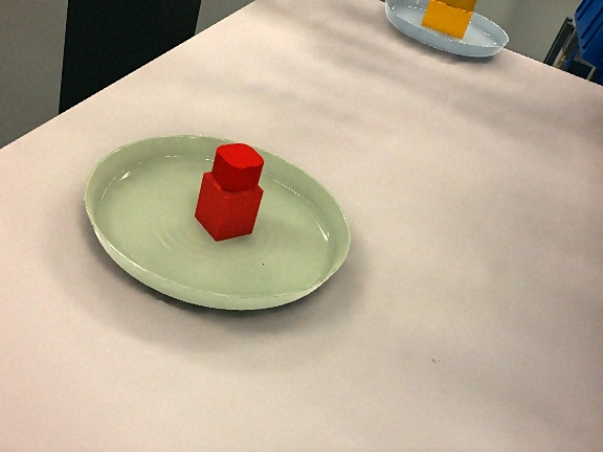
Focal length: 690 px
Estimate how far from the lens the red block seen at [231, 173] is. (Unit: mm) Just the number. 434
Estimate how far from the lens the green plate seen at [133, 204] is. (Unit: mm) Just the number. 470
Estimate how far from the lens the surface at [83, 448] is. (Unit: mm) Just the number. 322
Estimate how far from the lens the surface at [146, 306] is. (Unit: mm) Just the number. 405
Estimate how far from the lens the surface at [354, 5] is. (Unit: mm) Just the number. 987
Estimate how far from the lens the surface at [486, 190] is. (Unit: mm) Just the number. 638
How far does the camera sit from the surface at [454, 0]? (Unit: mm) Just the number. 948
